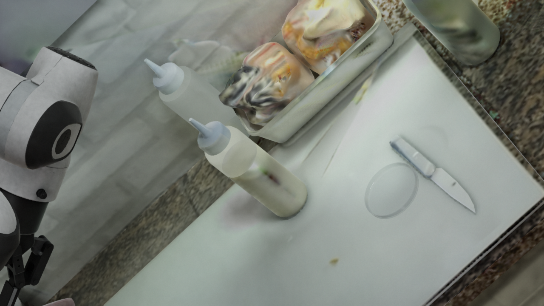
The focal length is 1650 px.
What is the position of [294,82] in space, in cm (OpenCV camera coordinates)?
(3.0, -9.5, 221.5)

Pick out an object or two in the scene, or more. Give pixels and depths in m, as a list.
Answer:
- knife [437, 177]: 2.059 m
- greyish-green bottle [458, 19]: 2.068 m
- small clear round lid [380, 193]: 2.112 m
- cream squeeze bottle [249, 174]: 2.117 m

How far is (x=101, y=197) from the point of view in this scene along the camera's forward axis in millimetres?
2360

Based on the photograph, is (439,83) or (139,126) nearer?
(439,83)

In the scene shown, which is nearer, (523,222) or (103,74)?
(523,222)

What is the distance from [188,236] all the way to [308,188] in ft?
0.679

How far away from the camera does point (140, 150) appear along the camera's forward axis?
7.663 ft

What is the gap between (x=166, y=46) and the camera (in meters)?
2.247

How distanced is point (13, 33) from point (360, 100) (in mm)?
470

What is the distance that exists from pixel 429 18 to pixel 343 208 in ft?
0.898

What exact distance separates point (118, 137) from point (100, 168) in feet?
0.184

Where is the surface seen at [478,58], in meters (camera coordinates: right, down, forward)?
(0.265, -0.121, 2.119)

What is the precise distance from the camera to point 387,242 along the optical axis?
2.064 m

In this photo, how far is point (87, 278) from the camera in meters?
2.406

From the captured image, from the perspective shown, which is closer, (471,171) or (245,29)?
(471,171)

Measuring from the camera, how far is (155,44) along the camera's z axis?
223.9 centimetres

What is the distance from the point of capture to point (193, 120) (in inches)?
81.44

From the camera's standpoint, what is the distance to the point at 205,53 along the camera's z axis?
2.278m
